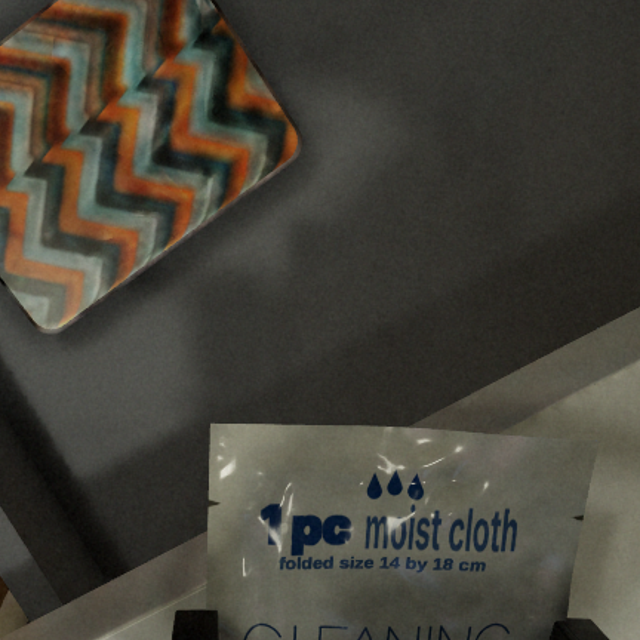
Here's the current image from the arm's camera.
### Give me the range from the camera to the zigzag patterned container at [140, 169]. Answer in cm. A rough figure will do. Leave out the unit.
32

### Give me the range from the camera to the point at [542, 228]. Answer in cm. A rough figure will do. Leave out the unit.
35

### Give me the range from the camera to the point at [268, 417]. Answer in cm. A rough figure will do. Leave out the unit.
35

